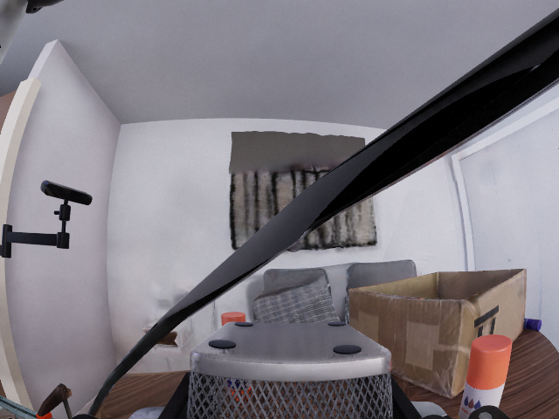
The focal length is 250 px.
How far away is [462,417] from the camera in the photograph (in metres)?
0.080

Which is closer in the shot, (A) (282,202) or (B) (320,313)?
(B) (320,313)

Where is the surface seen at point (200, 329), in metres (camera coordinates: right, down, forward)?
(-0.638, 0.969, 1.765)

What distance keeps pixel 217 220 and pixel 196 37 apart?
136.6 centimetres

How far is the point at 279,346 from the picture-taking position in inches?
3.20

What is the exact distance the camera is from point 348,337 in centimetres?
9.3

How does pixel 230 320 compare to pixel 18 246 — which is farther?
pixel 18 246

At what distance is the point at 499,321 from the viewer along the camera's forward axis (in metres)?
0.190

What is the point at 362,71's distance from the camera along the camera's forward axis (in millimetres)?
1521

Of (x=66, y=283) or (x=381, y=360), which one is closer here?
(x=381, y=360)

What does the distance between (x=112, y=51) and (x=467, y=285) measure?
1.967 metres

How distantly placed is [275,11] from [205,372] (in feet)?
4.835

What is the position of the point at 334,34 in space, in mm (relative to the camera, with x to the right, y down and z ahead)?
(331, -1046, 1194)

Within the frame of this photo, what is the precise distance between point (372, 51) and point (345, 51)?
18.5 cm

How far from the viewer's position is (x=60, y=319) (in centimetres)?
100.3

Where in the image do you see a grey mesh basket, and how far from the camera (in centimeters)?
[236,352], 7.2 centimeters

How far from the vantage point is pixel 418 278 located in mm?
401

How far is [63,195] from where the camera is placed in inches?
17.22
